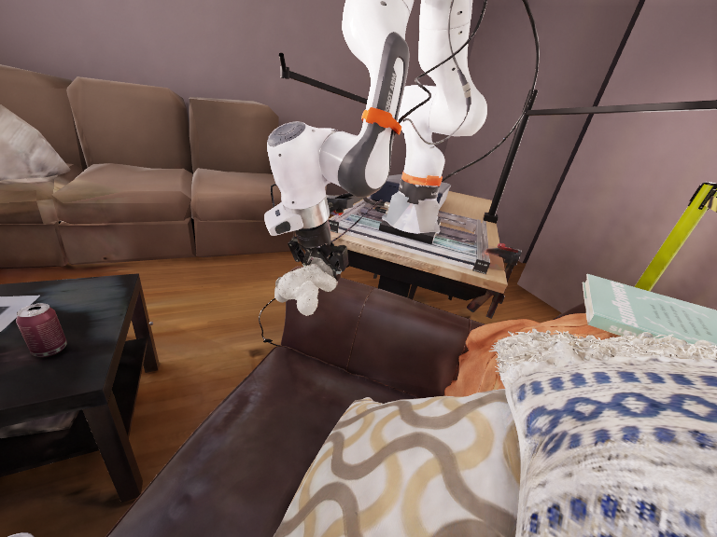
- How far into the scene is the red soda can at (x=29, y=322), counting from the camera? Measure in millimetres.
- 692 mm
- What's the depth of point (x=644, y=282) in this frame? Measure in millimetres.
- 1545 mm
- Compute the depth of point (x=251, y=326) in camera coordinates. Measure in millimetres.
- 1625 mm
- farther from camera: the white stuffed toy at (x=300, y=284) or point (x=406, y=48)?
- the white stuffed toy at (x=300, y=284)
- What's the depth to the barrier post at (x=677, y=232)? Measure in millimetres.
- 1423 mm
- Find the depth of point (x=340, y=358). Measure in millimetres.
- 853 mm
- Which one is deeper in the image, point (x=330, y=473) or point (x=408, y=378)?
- point (x=408, y=378)
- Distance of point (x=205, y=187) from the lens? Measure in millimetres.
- 2140 mm
